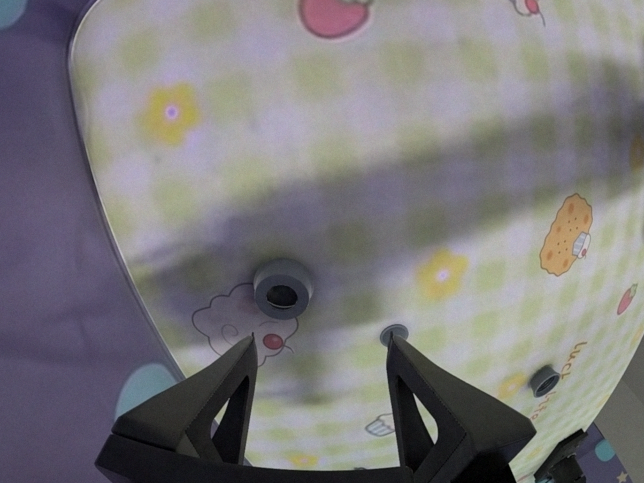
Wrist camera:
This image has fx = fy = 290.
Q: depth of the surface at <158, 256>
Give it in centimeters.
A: 16.4
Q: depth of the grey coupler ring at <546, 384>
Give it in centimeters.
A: 22.8
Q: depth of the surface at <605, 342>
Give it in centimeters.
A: 23.0
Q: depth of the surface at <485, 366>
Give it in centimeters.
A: 21.5
